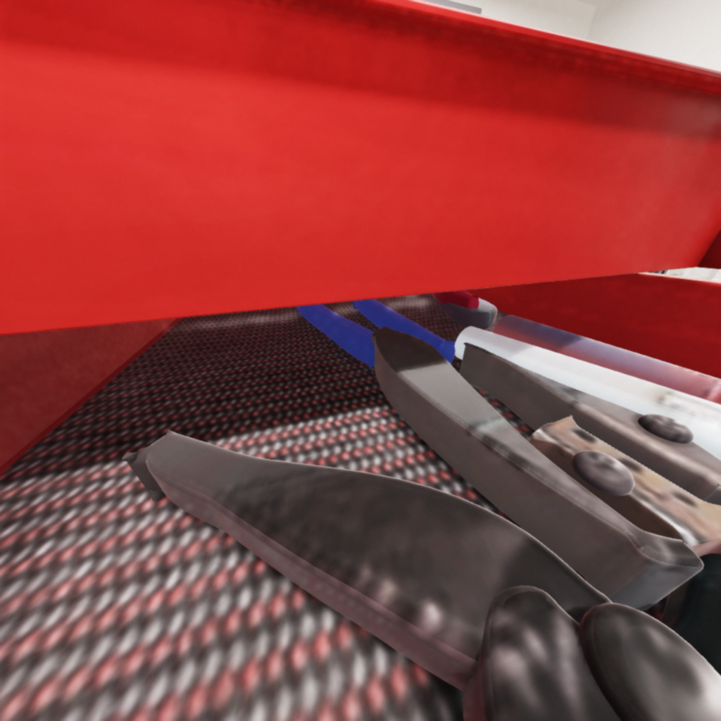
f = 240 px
[request] Depth reading at the point at 510,632, in cm?
[reply] 2.4 cm
[request] Would the point at 270,387 be farther from the viewpoint than the point at 136,648? Return a boolean.
[reply] True
[request] Say whether the point at 401,204 is located less than 2 cm from the camera that shot this. Return a boolean.
[reply] False
[request] How much distance separates the camera from the point at 609,77, in cm?
[reply] 4.3 cm
